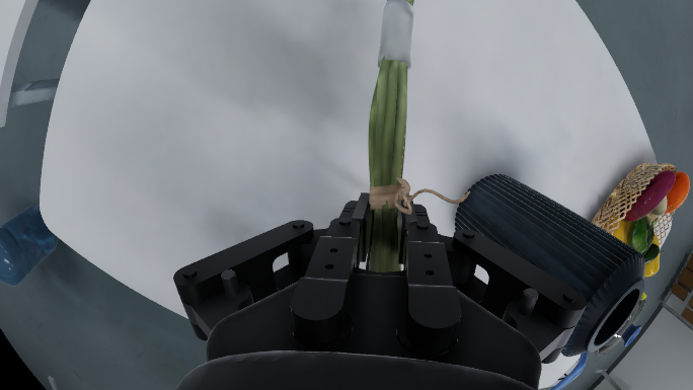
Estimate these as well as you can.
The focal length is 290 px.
<question>How far must I push the gripper forward so the fingertips line up with the purple eggplant near (655, 186)? I need it in centimetres. Return JSON.</question>
<answer>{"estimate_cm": 16.6}</answer>
<question>What's the forward offset of the wicker basket near (617, 197) from the fingertips along the tool axis? I need it in centimetres. Return JSON.</question>
<answer>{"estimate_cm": 19.9}</answer>
<question>How far to the left or right of where the gripper is pointing is the purple eggplant near (655, 186)? I need it in centimetres. Return JSON. Count right as positive.</question>
<answer>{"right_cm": 41.2}</answer>
<question>How far must the arm move sideways so the gripper is aligned with the wicker basket near (617, 197)? I need it in centimetres. Return JSON. Count right as positive.</question>
<answer>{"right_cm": 35.7}</answer>
